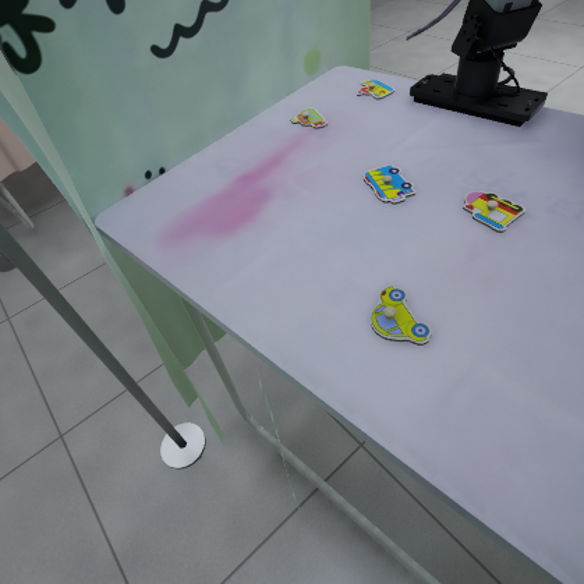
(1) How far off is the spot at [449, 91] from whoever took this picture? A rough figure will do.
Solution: 66 centimetres
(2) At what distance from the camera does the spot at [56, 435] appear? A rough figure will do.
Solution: 120 centimetres
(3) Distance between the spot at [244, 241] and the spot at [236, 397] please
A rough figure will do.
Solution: 62 centimetres
